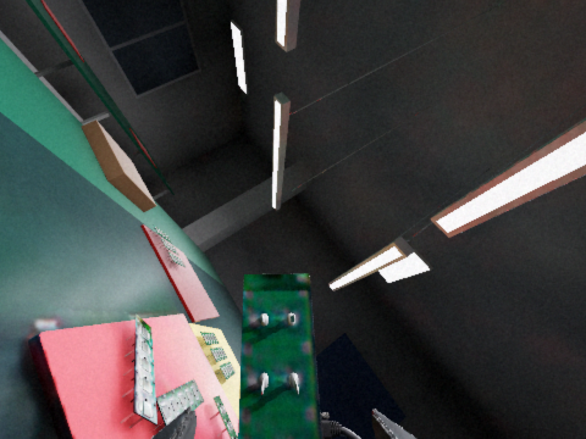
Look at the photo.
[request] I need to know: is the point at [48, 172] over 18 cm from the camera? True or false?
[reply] true
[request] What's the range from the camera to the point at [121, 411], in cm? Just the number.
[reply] 25.7
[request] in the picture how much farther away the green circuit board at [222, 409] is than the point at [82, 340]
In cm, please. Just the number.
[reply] 20.6
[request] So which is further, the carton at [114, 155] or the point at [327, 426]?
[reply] carton at [114, 155]
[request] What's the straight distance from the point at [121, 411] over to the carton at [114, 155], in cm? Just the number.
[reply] 82.4
